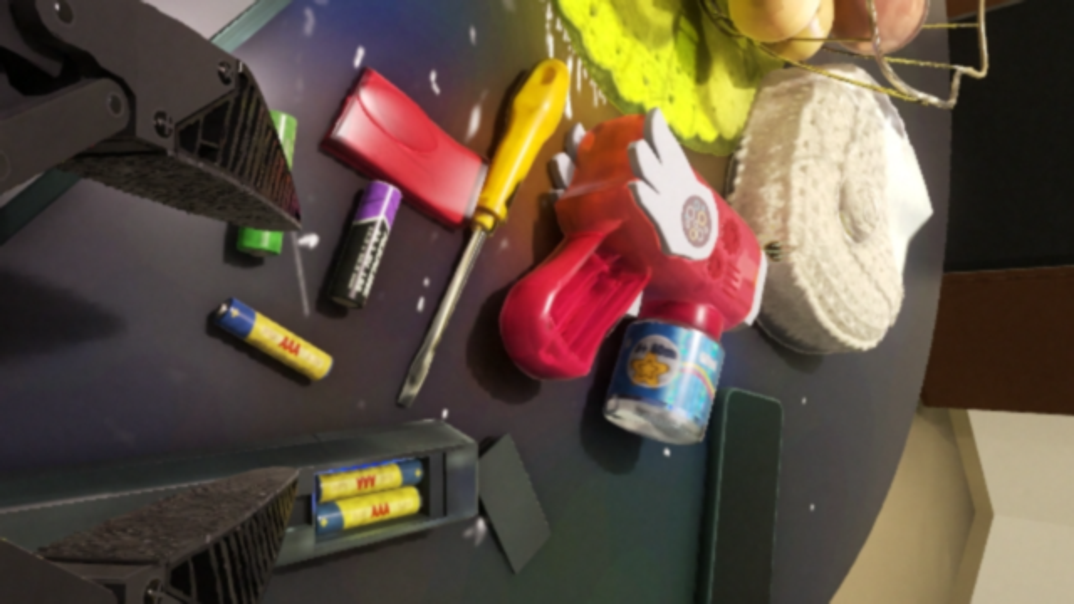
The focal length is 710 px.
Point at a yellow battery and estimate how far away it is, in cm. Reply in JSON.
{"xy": [244, 316], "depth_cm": 24.0}
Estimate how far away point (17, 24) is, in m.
0.10
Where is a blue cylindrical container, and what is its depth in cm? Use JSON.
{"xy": [663, 405], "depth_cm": 34.7}
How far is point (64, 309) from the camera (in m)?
0.21
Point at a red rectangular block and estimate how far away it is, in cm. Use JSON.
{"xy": [440, 183], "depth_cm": 30.5}
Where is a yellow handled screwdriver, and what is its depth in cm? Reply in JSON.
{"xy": [539, 106], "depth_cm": 32.8}
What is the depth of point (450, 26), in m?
0.32
